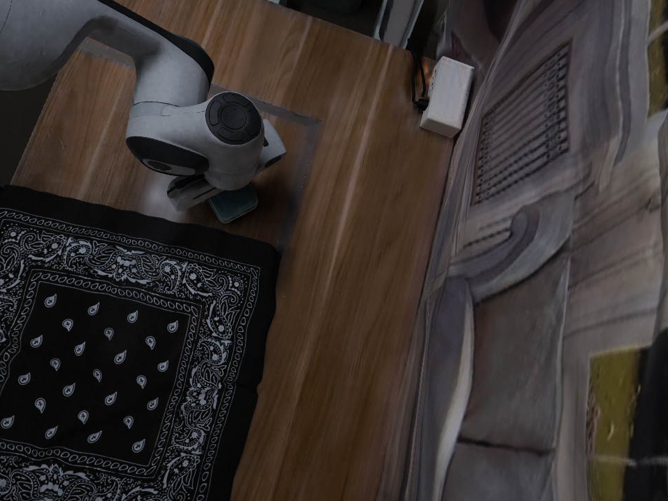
Q1. Need depth of the white power strip located at (444, 120) from the camera. (in centimetres) Just the number.
A1. 107.6

Q2. distance camera pixel (653, 240)
(in centimetres) Just the number.
A2. 41.6

Q3. What's the range from the camera to pixel (421, 151)? (in centimetres) Just the number.
A3. 110.6

Q4. Guess how far pixel (315, 397) is from the lens. (in centimetres) Just the number.
A4. 97.1

Q5. Please identify which of pixel (280, 151) and pixel (625, 416) is nearest the camera.
A5. pixel (625, 416)

Q6. Estimate the distance that separates pixel (280, 151) and the white power strip located at (444, 120). (in centimetres) Just the number.
A6. 36.9

Q7. Which one is closer up, pixel (621, 355) or pixel (238, 44)?
A7. pixel (621, 355)

